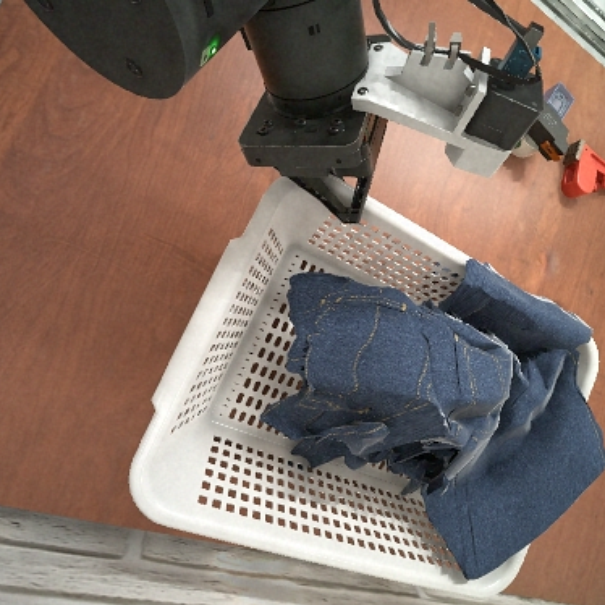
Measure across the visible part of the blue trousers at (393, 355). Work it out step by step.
True span ≈ 31.5 cm
Opposite edges: (289, 281), (583, 491)
Apparent span = √((583 - 289)² + (491 - 281)²) = 361 px
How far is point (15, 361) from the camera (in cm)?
30.4
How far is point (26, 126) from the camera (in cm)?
30.2
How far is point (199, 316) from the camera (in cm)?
24.8
